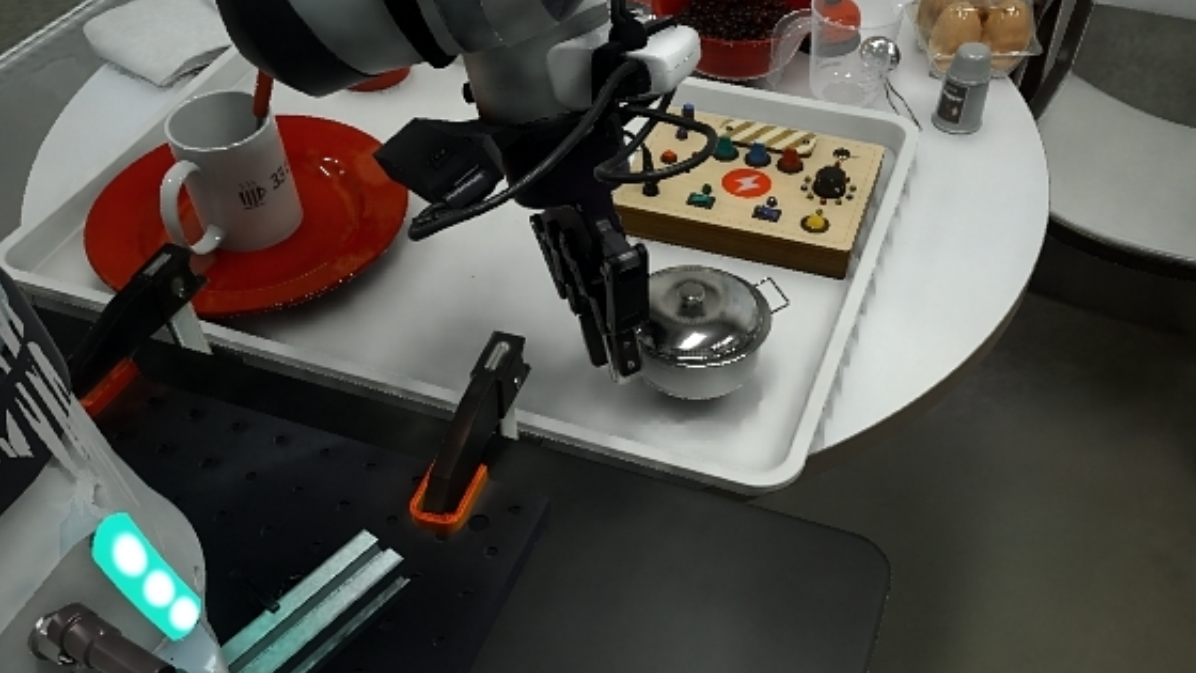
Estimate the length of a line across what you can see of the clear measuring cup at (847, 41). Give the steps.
Physical span ≈ 10.7 cm
Edges: (775, 24), (892, 53)
Span in pixels = √((892 - 775)² + (53 - 24)²) = 121 px
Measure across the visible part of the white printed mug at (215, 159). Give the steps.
Physical span ≈ 12.2 cm
Edges: (197, 96), (243, 251)
Span in pixels = √((243 - 197)² + (251 - 96)²) = 162 px
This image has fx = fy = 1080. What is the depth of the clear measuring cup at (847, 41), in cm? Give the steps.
Depth = focal length × physical span / span in pixels = 1080 × 10.7 / 121 = 95.5 cm
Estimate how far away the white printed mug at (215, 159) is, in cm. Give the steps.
Depth = focal length × physical span / span in pixels = 1080 × 12.2 / 162 = 81.3 cm
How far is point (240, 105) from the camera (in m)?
0.850
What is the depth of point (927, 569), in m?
1.560
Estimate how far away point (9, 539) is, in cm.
33.8
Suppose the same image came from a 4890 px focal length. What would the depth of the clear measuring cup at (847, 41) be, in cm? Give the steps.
Depth = focal length × physical span / span in pixels = 4890 × 10.7 / 121 = 432.4 cm
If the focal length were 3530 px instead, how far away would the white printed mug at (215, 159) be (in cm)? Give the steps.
Depth = focal length × physical span / span in pixels = 3530 × 12.2 / 162 = 265.8 cm
